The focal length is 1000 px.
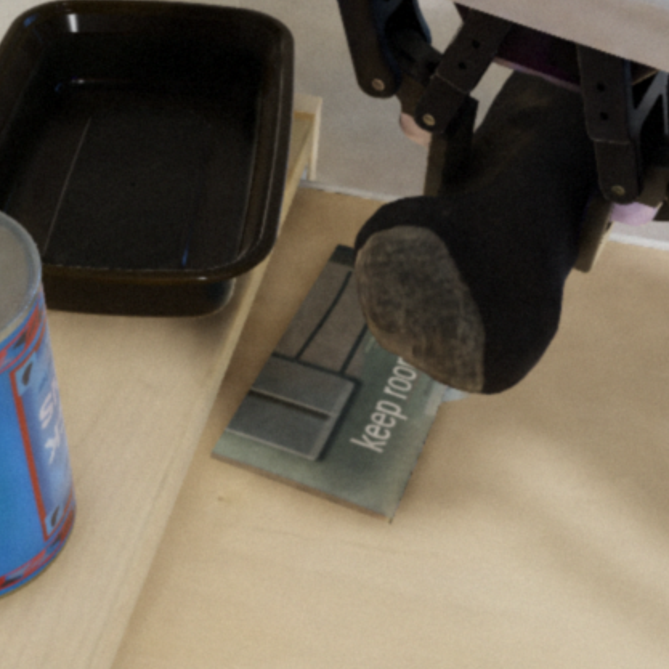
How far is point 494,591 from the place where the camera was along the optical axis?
386 mm

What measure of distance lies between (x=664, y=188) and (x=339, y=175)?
41.7 cm

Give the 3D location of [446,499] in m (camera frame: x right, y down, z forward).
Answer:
(0.045, 0.068, 0.416)

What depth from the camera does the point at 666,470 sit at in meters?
0.438

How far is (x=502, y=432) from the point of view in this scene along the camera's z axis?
1.460 ft

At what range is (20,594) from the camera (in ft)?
1.071

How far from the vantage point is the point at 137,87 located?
54.8 cm

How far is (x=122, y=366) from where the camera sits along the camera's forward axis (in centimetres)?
40.5

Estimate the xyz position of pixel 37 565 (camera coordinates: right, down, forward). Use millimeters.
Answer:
(-100, 77, 326)

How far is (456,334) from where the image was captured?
0.293 meters

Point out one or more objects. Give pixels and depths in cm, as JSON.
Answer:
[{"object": "black container", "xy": [97, 95], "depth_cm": 54.1}]

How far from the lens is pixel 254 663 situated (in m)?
0.355
